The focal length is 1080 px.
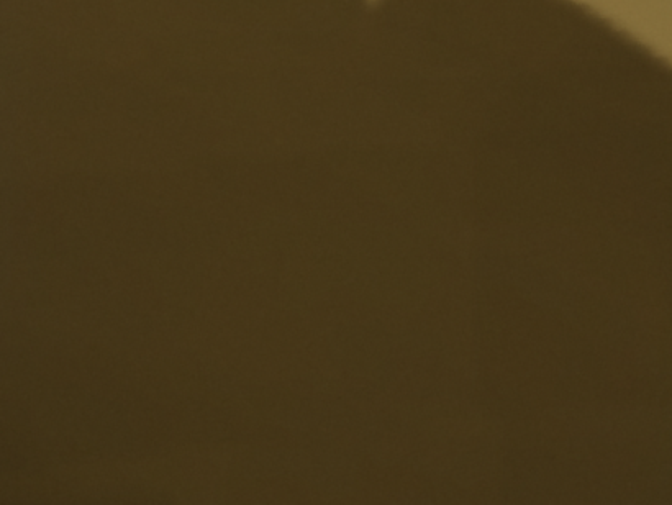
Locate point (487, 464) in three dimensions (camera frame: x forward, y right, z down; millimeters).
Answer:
(79, 11, 16)

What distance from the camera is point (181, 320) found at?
3.12 inches

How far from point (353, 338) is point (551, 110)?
0.023 m

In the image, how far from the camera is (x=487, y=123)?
0.266 ft

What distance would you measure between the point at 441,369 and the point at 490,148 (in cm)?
1.7

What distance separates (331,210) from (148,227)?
14 mm

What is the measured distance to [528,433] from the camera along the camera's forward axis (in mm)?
80

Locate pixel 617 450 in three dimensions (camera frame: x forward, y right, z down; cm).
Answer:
(8.0, 2.1, 1.5)

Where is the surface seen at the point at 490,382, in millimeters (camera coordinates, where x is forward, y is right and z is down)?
(80, 11, 10)

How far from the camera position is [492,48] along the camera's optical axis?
3.21 inches

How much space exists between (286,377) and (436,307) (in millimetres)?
12

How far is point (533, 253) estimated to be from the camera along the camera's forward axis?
0.081 metres

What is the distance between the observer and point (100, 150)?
0.080 m

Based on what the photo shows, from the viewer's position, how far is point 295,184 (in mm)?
80

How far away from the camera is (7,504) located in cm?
7.8

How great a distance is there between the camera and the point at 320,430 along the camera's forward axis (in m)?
0.079
